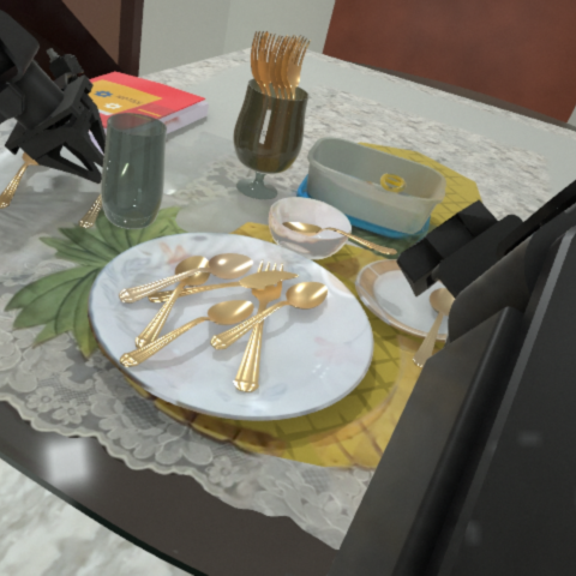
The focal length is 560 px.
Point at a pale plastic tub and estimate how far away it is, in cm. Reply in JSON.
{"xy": [352, 180], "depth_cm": 72.3}
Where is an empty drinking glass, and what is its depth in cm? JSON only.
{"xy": [129, 196], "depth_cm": 60.0}
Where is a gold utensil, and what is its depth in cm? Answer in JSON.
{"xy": [251, 361], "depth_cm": 48.1}
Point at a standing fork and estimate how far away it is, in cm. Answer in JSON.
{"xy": [264, 79], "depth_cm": 71.4}
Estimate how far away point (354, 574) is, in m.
0.175
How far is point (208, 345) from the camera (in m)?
0.502
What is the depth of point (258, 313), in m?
0.524
